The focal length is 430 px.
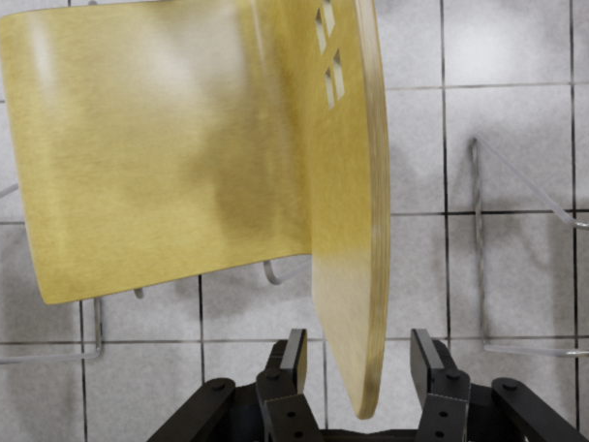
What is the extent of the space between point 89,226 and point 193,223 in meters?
0.137

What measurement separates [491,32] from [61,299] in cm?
98.4

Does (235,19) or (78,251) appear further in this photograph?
(78,251)

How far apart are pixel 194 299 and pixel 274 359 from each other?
966 millimetres

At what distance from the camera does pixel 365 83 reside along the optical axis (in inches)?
6.87

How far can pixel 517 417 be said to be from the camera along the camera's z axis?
5.33 inches

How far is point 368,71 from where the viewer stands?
0.173 meters

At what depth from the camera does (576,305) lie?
3.201 ft

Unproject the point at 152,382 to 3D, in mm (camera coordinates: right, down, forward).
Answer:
(-337, 386, 1162)

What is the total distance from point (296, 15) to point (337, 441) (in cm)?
31.7

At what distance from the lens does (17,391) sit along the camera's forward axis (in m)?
1.220

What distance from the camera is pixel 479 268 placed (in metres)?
0.985

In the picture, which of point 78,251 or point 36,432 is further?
point 36,432

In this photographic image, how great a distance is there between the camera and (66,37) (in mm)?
596

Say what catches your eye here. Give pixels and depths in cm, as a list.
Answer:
- wooden chair (269, 71): 58.3 cm

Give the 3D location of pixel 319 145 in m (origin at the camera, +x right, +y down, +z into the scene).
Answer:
(0.022, -0.064, 0.352)

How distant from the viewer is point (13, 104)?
624 mm

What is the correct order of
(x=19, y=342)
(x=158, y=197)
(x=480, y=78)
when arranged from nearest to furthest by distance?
(x=158, y=197), (x=480, y=78), (x=19, y=342)
